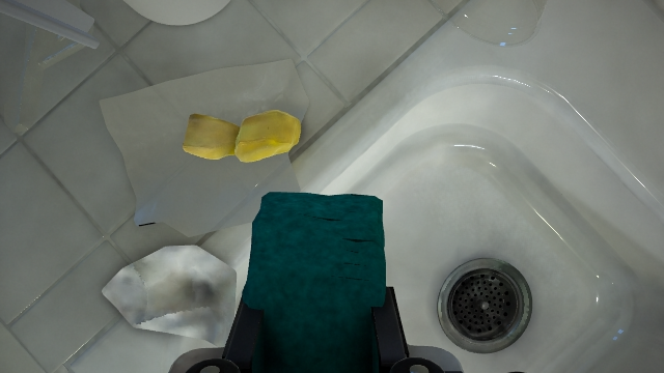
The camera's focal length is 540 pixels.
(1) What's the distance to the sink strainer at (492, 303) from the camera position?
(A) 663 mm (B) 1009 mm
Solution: A
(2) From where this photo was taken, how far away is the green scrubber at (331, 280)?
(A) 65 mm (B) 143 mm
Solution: B
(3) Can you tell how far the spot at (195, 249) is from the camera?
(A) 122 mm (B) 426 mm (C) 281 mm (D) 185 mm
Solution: B
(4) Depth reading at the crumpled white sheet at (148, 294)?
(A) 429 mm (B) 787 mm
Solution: A
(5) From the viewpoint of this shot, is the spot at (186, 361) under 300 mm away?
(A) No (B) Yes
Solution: B
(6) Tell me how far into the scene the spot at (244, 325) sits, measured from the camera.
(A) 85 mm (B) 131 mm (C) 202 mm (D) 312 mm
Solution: B
